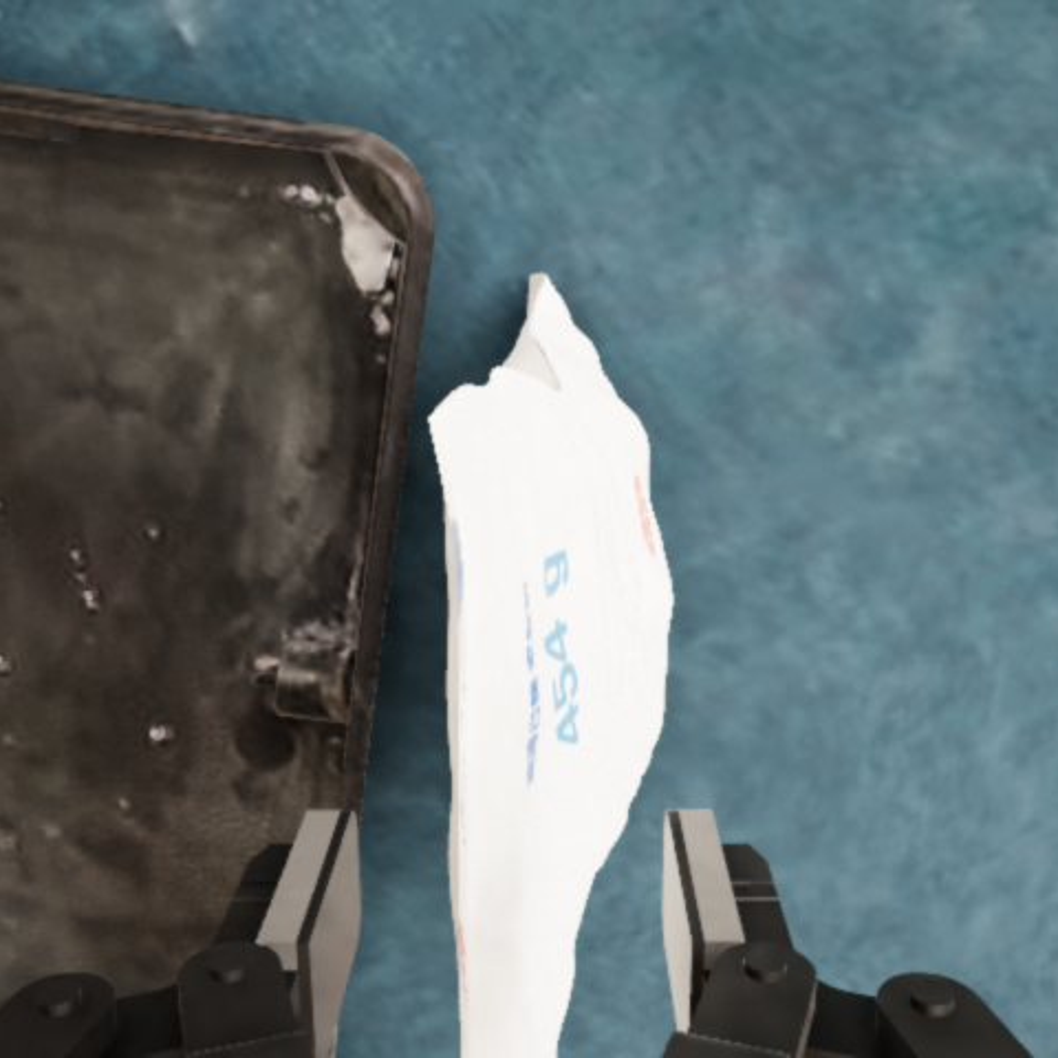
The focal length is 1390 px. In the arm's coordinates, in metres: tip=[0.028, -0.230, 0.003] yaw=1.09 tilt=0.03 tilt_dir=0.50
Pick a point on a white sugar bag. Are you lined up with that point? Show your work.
White sugar bag: at (525, 662)
Where the gripper would land: (510, 805)
Error right in the picture ~ 0.003 m
Error up in the picture ~ 0.021 m
Picture right, in the arm's axes = (cos(yaw), sin(yaw)) = (cos(1.09), sin(1.09)) = (0.462, 0.887)
Picture up, in the arm's axes = (-sin(yaw), cos(yaw)) = (-0.887, 0.462)
Move = error right * picture right + error up * picture up = 0.003 * (0.462, 0.887) + 0.021 * (-0.887, 0.462) = (-0.017, 0.012) m
Target = tip + move = (0.028, -0.230) + (-0.017, 0.012) = (0.011, -0.218) m
Distance to move = sqrt((-0.017)**2 + 0.012**2) = 0.021 m
Lined up (within 0.02 m)? 0.021 >= 0.02, so no
